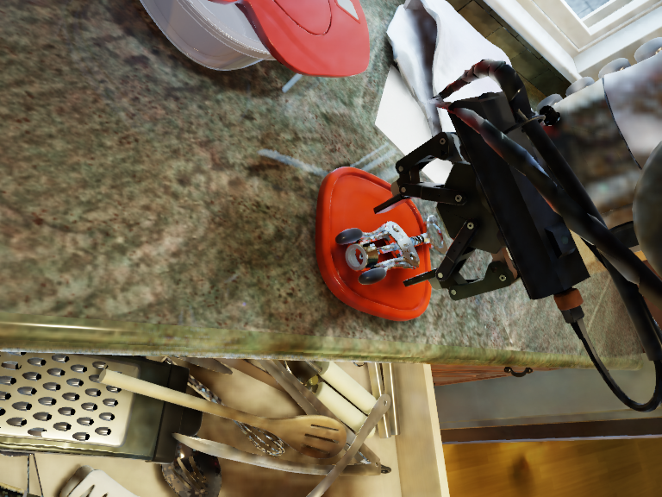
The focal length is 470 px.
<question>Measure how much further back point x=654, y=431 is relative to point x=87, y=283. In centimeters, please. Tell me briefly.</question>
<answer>67.2cm more distance.</answer>
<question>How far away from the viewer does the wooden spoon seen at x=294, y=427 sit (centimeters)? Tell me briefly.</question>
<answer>Roughly 51.9cm.</answer>
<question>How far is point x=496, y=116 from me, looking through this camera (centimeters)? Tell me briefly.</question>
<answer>Looks like 28.8cm.</answer>
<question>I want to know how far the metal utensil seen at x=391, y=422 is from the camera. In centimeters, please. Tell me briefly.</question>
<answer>Close to 64.8cm.</answer>
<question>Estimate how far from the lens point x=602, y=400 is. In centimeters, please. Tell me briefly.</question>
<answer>The depth is 101.2cm.</answer>
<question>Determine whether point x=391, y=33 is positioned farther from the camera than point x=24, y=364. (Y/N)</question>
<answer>Y.</answer>
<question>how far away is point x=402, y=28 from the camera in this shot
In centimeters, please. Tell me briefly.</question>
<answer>The depth is 69.8cm.</answer>
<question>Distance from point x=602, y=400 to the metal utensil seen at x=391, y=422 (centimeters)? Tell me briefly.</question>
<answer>Best guess: 62.7cm.</answer>
